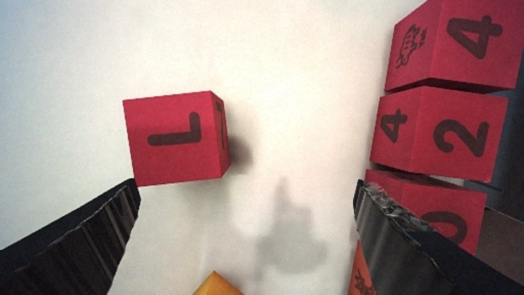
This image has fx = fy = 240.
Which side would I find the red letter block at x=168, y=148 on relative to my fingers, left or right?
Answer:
Left
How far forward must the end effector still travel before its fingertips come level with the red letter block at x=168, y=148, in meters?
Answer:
About 0.049 m
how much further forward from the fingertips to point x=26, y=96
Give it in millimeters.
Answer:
About 108 mm
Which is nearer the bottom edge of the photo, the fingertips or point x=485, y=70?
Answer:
The fingertips
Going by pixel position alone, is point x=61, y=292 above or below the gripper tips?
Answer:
Below
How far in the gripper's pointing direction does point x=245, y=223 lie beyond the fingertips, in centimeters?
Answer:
About 6.5 cm
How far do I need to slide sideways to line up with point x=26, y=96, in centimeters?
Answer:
Left: 17.0 cm
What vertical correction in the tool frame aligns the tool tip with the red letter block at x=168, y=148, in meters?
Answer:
Down: 0.011 m
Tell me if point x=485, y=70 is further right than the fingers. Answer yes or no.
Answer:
Yes
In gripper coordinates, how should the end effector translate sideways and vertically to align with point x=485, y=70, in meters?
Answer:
Right: 0.131 m; up: 0.026 m
